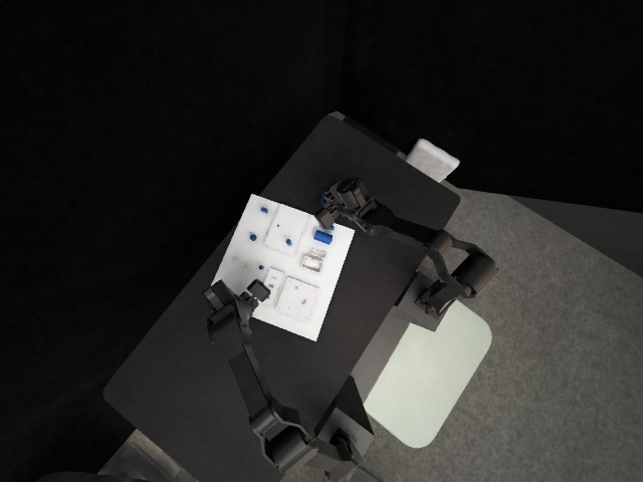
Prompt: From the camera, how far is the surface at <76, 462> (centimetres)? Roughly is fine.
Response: 145 cm.

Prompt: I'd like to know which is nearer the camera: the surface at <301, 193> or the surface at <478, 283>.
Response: The surface at <478, 283>.

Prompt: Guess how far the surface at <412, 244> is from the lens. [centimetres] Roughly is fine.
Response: 54 cm.

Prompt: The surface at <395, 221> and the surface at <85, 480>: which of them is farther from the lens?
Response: The surface at <85, 480>.

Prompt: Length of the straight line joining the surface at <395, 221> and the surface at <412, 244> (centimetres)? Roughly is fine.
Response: 7 cm.

